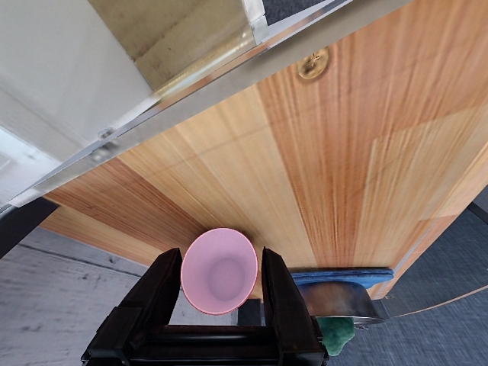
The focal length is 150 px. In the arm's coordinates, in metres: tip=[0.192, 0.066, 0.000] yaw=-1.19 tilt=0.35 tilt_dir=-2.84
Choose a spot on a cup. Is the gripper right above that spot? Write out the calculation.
Cup: pixel (229, 253)
Where the gripper would land: (224, 244)
Gap right in the image ≈ 0.002 m
Gap up in the image ≈ -0.018 m
Image right, in the arm's axes = (cos(yaw), sin(yaw)) = (cos(-1.19), sin(-1.19)) = (0.372, -0.928)
Image up, in the arm's axes = (-sin(yaw), cos(yaw)) = (0.928, 0.372)
Move = gap right × image right + gap up × image up = 0.002 × (0.372, -0.928) + (-0.018) × (0.928, 0.372) = (-0.016, -0.009) m
New position = tip + move = (0.192, 0.066) + (-0.016, -0.009) = (0.176, 0.057) m
Length of the move = √((-0.016)² + (-0.009)²) = 0.018 m
Lined up (within 0.02 m)? 0.018 < 0.02, so yes
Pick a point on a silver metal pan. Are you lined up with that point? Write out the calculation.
Silver metal pan: pixel (354, 294)
Where the gripper would land: (224, 244)
Gap right in the image ≈ 0.118 m
Gap up in the image ≈ -0.058 m
Image right, in the arm's axes = (cos(yaw), sin(yaw)) = (cos(-1.19), sin(-1.19)) = (0.372, -0.928)
Image up, in the arm's axes = (-sin(yaw), cos(yaw)) = (0.928, 0.372)
Move = gap right × image right + gap up × image up = 0.118 × (0.372, -0.928) + (-0.058) × (0.928, 0.372) = (-0.010, -0.131) m
New position = tip + move = (0.192, 0.066) + (-0.010, -0.131) = (0.182, -0.065) m
Length of the move = √((-0.010)² + (-0.131)²) = 0.131 m
Lined up (within 0.02 m)? 0.131 ≥ 0.02, so no
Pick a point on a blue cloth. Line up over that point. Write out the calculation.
Blue cloth: pixel (367, 280)
Where the gripper would land: (224, 244)
Gap right in the image ≈ 0.132 m
Gap up in the image ≈ -0.054 m
Image right, in the arm's axes = (cos(yaw), sin(yaw)) = (cos(-1.19), sin(-1.19)) = (0.372, -0.928)
Image up, in the arm's axes = (-sin(yaw), cos(yaw)) = (0.928, 0.372)
Move = gap right × image right + gap up × image up = 0.132 × (0.372, -0.928) + (-0.054) × (0.928, 0.372) = (-0.001, -0.143) m
New position = tip + move = (0.192, 0.066) + (-0.001, -0.143) = (0.191, -0.077) m
Length of the move = √((-0.001)² + (-0.143)²) = 0.143 m
Lined up to begin with (within 0.02 m)? 0.143 ≥ 0.02, so no
